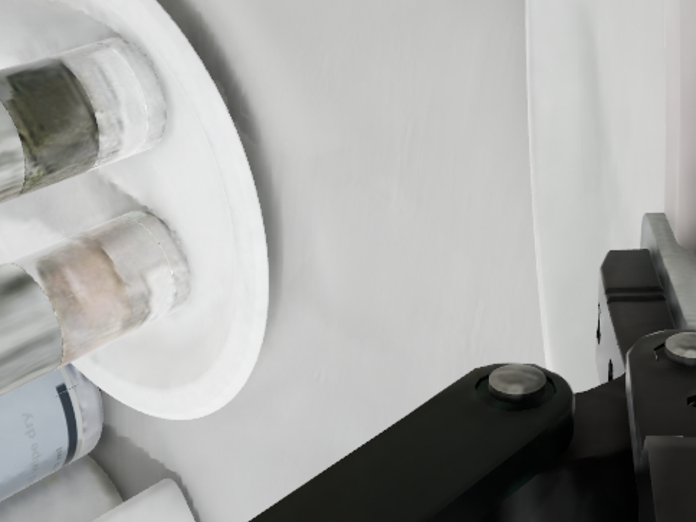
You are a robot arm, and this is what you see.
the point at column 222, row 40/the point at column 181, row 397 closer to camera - the point at column 222, row 40
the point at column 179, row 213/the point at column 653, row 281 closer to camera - the point at column 653, row 281
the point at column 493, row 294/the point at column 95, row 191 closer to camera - the point at column 493, row 294
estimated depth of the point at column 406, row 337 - 491 mm
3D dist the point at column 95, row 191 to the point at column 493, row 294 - 238 mm
